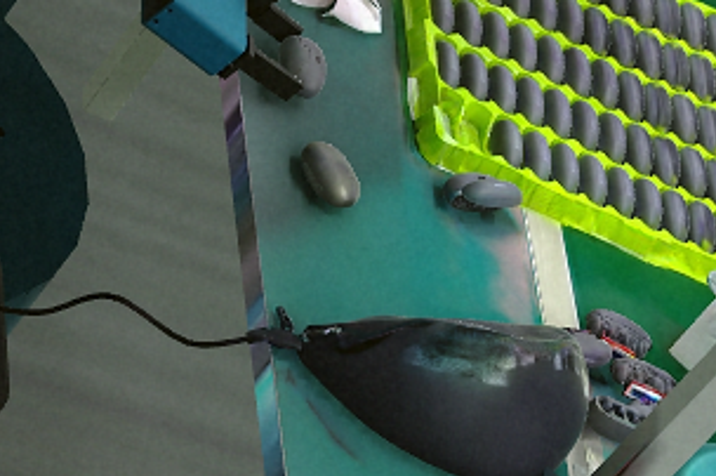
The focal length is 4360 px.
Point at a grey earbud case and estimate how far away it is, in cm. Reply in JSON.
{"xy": [316, 163], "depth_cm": 381.0}
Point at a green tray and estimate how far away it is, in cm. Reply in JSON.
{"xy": [465, 123], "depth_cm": 401.3}
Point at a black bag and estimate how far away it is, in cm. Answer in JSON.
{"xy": [481, 420], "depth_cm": 365.9}
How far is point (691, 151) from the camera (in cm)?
414.3
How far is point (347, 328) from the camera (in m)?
3.65
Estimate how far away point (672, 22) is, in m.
4.28
